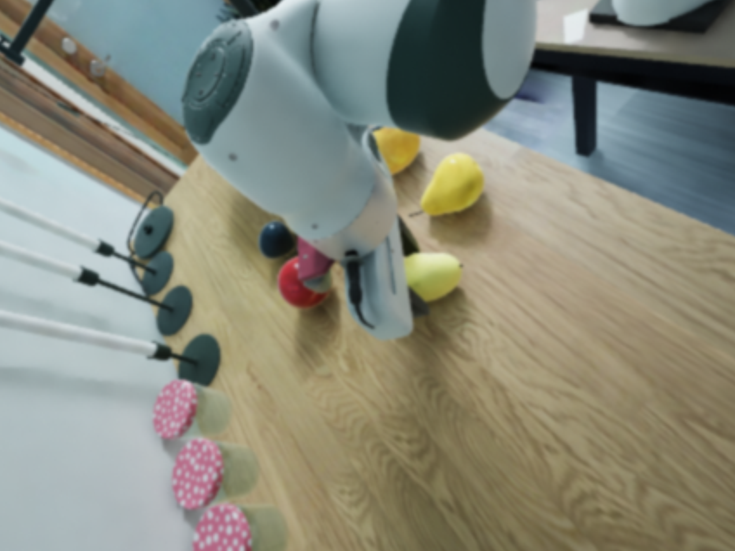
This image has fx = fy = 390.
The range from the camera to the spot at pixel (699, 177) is 122 centimeters.
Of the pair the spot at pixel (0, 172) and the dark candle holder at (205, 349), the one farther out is the spot at pixel (0, 172).
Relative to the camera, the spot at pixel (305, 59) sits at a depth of 25 centimeters.
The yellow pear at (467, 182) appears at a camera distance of 50 centimeters.
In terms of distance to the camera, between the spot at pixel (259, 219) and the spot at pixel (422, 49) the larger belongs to the spot at pixel (259, 219).
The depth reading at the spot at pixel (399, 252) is 40 centimeters.
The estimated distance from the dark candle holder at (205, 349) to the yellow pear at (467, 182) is 52 centimeters.
